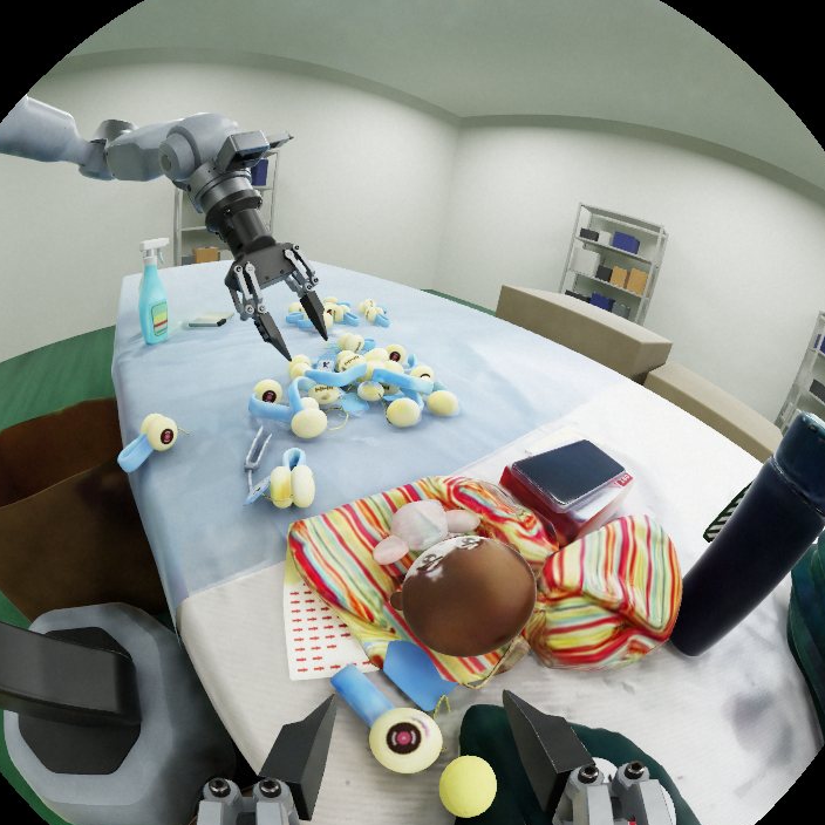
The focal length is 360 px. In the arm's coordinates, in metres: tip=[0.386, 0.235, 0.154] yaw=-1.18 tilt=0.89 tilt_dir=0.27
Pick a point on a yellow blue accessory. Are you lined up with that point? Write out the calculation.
Yellow blue accessory: pixel (413, 750)
Where the gripper would land if lowered vertically: (398, 725)
Offset right in the image ≈ 0.008 m
Offset up in the image ≈ -0.016 m
Image right, in the arm's axes = (cos(yaw), sin(yaw)) = (cos(-1.18), sin(-1.18)) = (0.381, -0.925)
Image up, in the arm's axes = (-sin(yaw), cos(yaw)) = (0.925, 0.381)
Move = offset right × image right + offset up × image up = 0.008 × (0.381, -0.925) + (-0.016) × (0.925, 0.381) = (-0.012, -0.013) m
New position = tip + move = (0.386, 0.235) + (-0.012, -0.013) = (0.374, 0.222) m
Distance to move = √((-0.012)² + (-0.013)²) = 0.018 m
Lined up (within 0.02 m)? 0.018 < 0.02, so yes
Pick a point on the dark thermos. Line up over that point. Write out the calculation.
Dark thermos: pixel (748, 543)
Where the gripper would land if lowered vertically: (398, 725)
Offset right in the image ≈ 0.274 m
Offset up in the image ≈ 0.064 m
Image right, in the arm's axes = (cos(yaw), sin(yaw)) = (cos(-1.18), sin(-1.18)) = (0.381, -0.925)
Image up, in the arm's axes = (-sin(yaw), cos(yaw)) = (0.925, 0.381)
Move = offset right × image right + offset up × image up = 0.274 × (0.381, -0.925) + 0.064 × (0.925, 0.381) = (0.164, -0.229) m
New position = tip + move = (0.386, 0.235) + (0.164, -0.229) = (0.550, 0.006) m
Distance to move = √(0.164² + (-0.229)²) = 0.282 m
Lined up already (within 0.02 m)? 0.282 ≥ 0.02, so no
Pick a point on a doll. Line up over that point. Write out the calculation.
Doll: pixel (461, 581)
Where the gripper would land if lowered vertically: (398, 725)
Offset right in the image ≈ 0.039 m
Offset up in the image ≈ 0.091 m
Image right, in the arm's axes = (cos(yaw), sin(yaw)) = (cos(-1.18), sin(-1.18)) = (0.381, -0.925)
Image up, in the arm's axes = (-sin(yaw), cos(yaw)) = (0.925, 0.381)
Move = offset right × image right + offset up × image up = 0.039 × (0.381, -0.925) + 0.091 × (0.925, 0.381) = (0.099, -0.001) m
New position = tip + move = (0.386, 0.235) + (0.099, -0.001) = (0.485, 0.234) m
Distance to move = √(0.099² + (-0.001)²) = 0.099 m
Lined up already (within 0.02 m)? 0.099 ≥ 0.02, so no
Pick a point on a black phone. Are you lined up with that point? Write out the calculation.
Black phone: pixel (554, 477)
Where the gripper would land if lowered vertically: (398, 725)
Offset right in the image ≈ 0.158 m
Offset up in the image ≈ 0.220 m
Image right, in the arm's axes = (cos(yaw), sin(yaw)) = (cos(-1.18), sin(-1.18)) = (0.381, -0.925)
Image up, in the arm's axes = (-sin(yaw), cos(yaw)) = (0.925, 0.381)
Move = offset right × image right + offset up × image up = 0.158 × (0.381, -0.925) + 0.220 × (0.925, 0.381) = (0.264, -0.062) m
New position = tip + move = (0.386, 0.235) + (0.264, -0.062) = (0.650, 0.173) m
Distance to move = √(0.264² + (-0.062)²) = 0.271 m
Lined up (within 0.02 m)? 0.271 ≥ 0.02, so no
